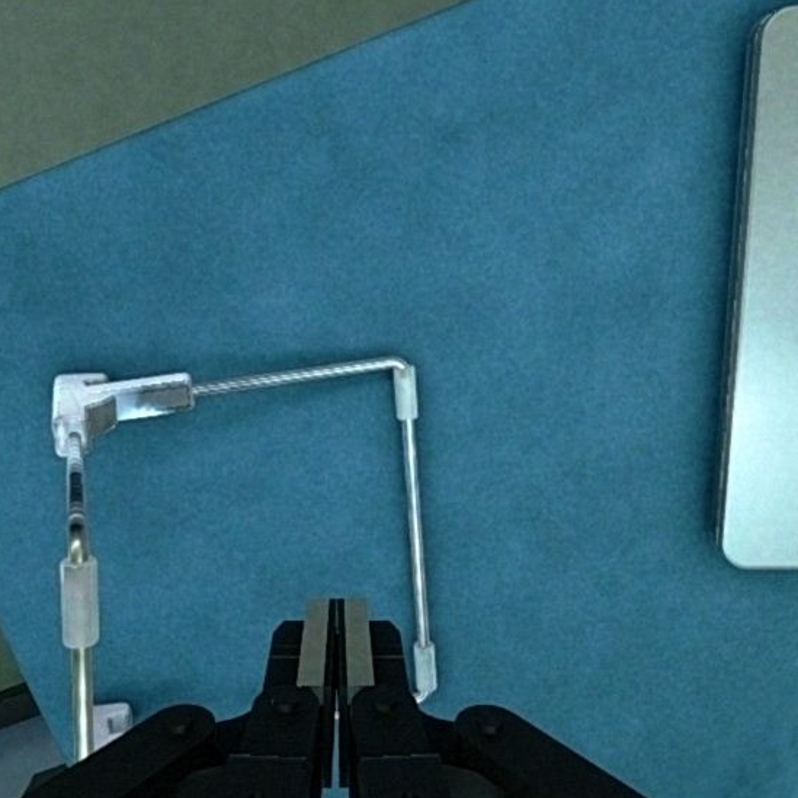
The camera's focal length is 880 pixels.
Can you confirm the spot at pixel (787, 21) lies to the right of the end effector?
yes

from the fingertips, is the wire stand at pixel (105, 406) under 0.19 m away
yes

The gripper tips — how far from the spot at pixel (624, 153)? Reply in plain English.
Approximately 0.231 m.

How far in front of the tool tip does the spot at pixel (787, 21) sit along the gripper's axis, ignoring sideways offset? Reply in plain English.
0.155 m or so.

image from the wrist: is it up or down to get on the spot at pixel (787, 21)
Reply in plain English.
Up, as the camera sees it.

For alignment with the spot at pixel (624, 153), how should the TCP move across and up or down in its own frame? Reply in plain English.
Shift 0.110 m right and 0.109 m up.

